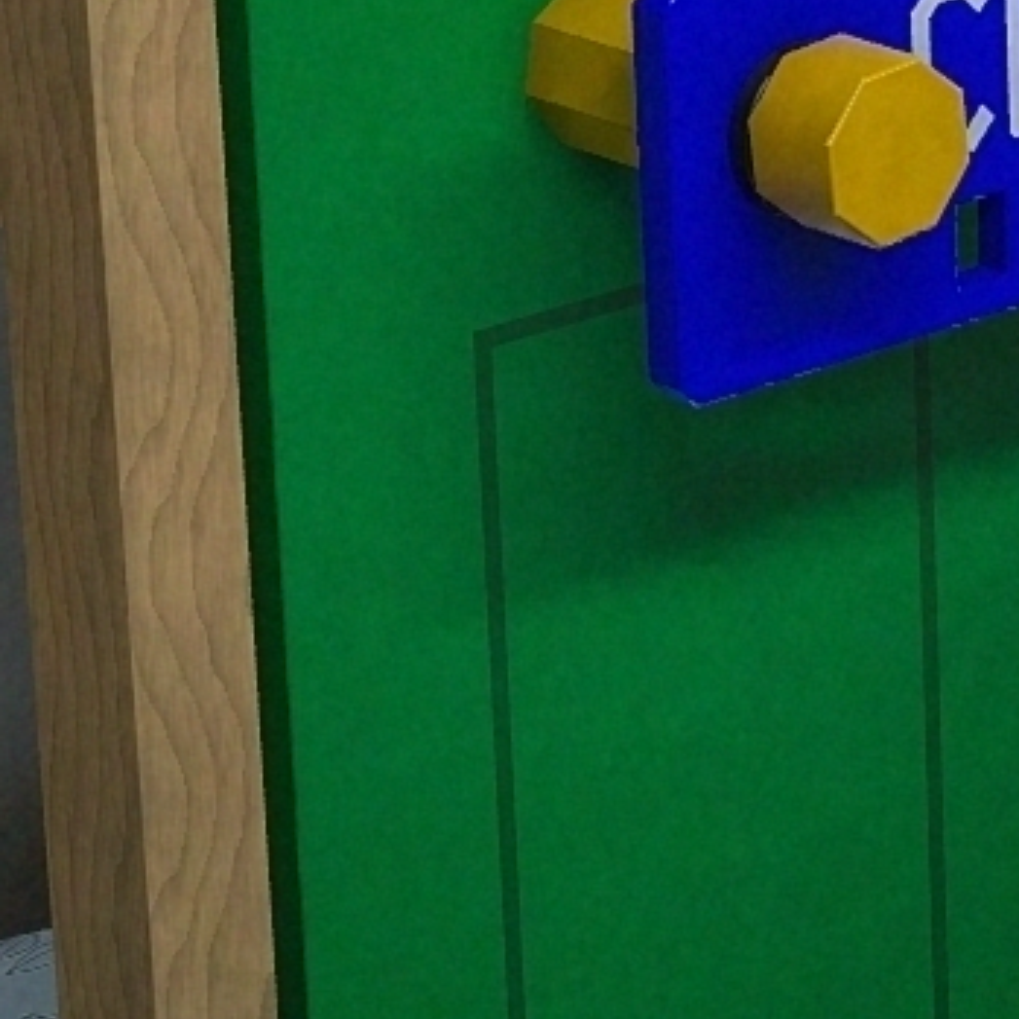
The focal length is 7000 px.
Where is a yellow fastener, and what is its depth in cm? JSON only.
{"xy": [854, 150], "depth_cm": 91.0}
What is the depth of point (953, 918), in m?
1.044
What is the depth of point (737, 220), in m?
0.927
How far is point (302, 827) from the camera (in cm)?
95.4
